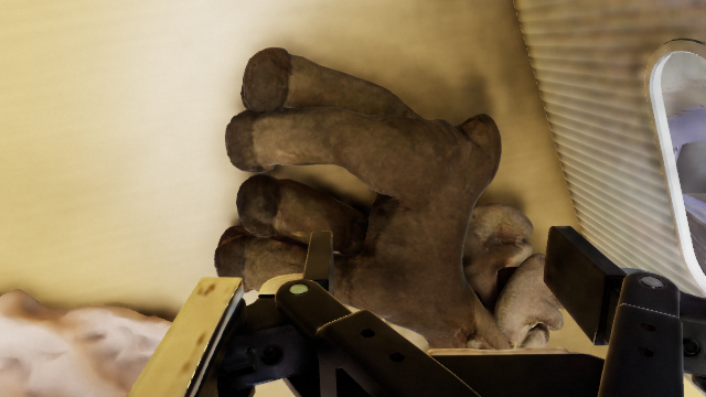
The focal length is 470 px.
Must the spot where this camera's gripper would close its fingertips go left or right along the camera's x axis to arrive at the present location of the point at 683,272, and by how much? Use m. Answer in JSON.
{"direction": "right", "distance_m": 0.106}

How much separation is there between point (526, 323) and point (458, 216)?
2.92 inches

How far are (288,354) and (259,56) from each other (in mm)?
140

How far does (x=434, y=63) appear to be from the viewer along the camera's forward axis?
24.4 centimetres

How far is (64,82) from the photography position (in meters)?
0.22

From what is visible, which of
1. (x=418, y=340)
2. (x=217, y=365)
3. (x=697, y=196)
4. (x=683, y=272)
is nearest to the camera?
(x=217, y=365)

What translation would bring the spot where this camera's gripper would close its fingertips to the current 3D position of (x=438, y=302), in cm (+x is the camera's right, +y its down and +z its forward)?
(1.0, 3.3, 5.0)

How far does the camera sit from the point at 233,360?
0.11 metres

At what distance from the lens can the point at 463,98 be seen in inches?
9.93

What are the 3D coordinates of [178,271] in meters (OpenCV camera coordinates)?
(-0.098, 0.041, 0.262)

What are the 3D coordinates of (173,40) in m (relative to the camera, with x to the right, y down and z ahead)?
(-0.086, -0.076, 0.225)

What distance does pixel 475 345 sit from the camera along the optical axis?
234 mm

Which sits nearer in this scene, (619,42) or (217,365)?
(217,365)

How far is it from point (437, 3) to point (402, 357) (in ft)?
0.65

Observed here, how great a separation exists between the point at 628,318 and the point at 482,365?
0.105 feet

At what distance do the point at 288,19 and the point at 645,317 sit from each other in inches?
7.71

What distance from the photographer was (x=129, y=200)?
0.25 meters

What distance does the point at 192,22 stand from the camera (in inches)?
8.79

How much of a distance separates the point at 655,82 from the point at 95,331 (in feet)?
0.92

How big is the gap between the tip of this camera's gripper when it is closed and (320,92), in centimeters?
9.1

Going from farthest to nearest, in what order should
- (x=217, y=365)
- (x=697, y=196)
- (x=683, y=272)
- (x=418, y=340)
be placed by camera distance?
1. (x=418, y=340)
2. (x=697, y=196)
3. (x=683, y=272)
4. (x=217, y=365)

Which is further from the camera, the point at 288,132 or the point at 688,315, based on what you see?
the point at 288,132

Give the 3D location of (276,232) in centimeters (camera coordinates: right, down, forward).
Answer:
(-3.8, 1.7, 23.4)

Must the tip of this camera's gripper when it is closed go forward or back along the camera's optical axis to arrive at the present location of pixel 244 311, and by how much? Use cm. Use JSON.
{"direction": "back", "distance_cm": 6.2}

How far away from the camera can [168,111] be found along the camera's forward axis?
0.770ft

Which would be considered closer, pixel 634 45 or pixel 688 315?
pixel 688 315

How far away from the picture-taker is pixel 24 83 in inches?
8.74
